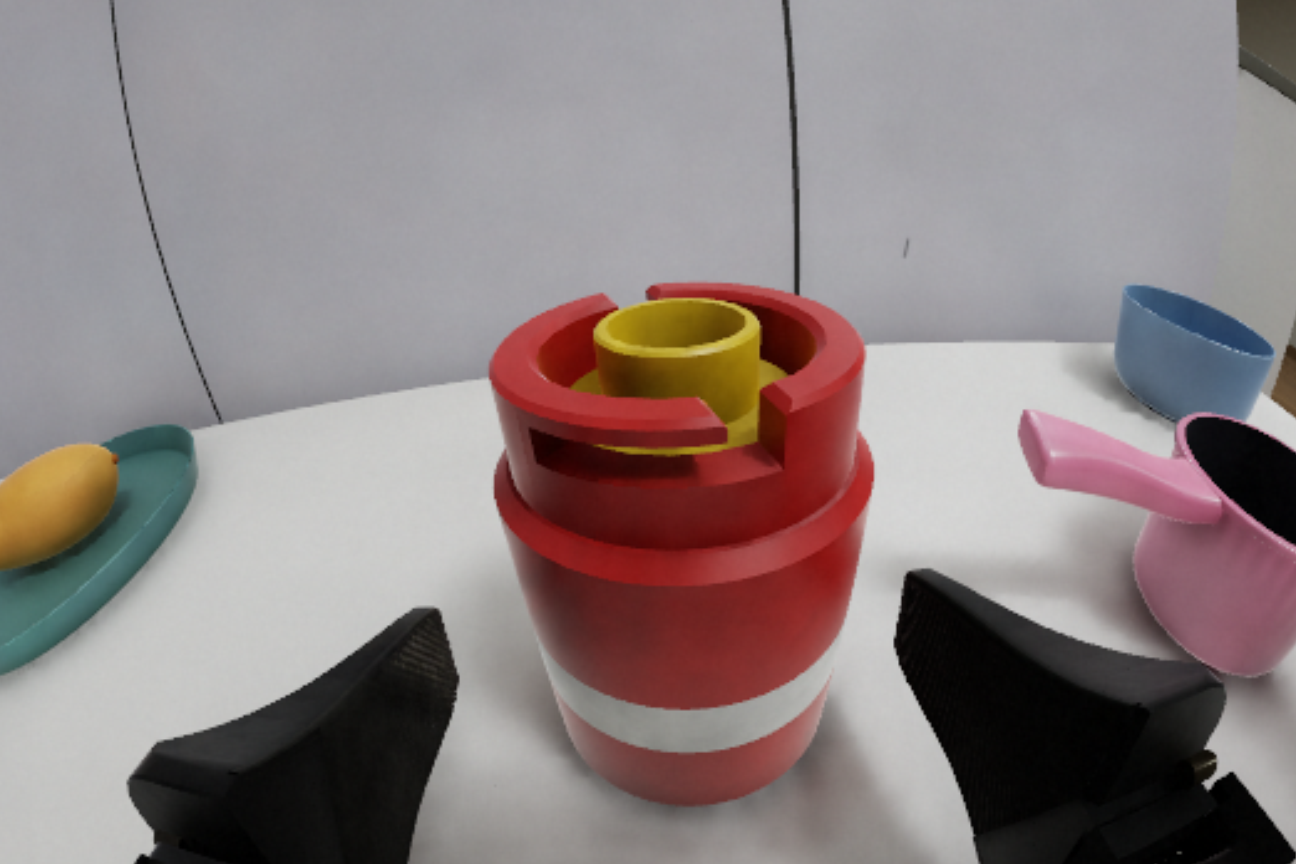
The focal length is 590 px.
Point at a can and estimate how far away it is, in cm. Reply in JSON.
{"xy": [626, 602], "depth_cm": 8.3}
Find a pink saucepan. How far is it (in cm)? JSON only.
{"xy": [1252, 587], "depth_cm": 10.0}
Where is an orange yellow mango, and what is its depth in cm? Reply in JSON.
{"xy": [60, 507], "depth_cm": 20.9}
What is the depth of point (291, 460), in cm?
28.6
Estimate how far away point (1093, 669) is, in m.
0.062
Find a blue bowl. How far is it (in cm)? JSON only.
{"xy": [1183, 346], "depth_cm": 20.7}
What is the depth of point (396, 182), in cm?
27.7
